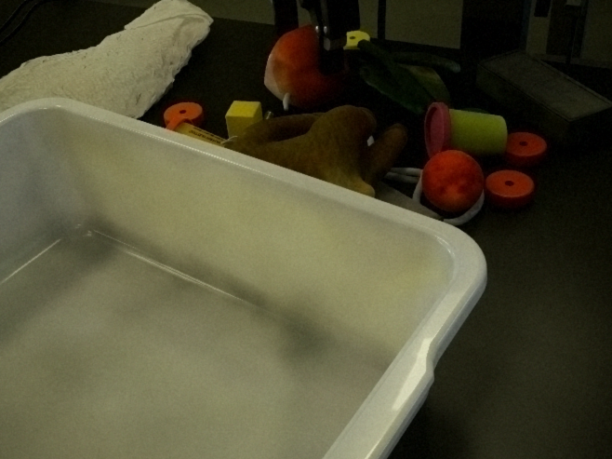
What distance is the grey block at 539,92 from the camera at?
About 640mm.
Let me know the depth of pixel 158,248.
About 541mm.
what is distance of pixel 549,246 to the camera
About 529mm.
Depth estimate for the red disc at 502,190, please.
About 564mm.
From the camera, how far is pixel 114,266?
About 543mm.
